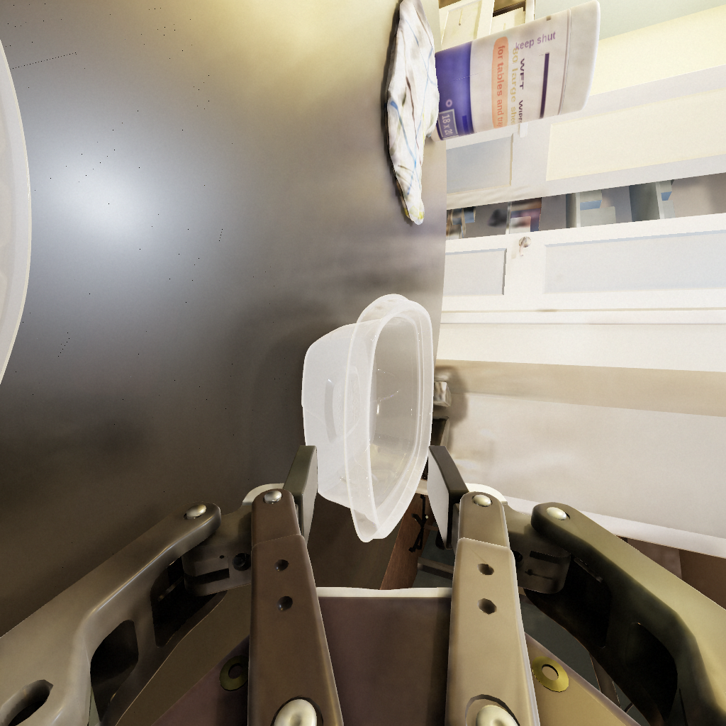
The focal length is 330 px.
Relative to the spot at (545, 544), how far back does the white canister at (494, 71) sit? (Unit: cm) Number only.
34.7
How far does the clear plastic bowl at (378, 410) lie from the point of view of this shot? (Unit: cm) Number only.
34.8
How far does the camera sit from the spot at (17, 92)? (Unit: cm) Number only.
9.5
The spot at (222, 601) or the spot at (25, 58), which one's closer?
spot at (25, 58)
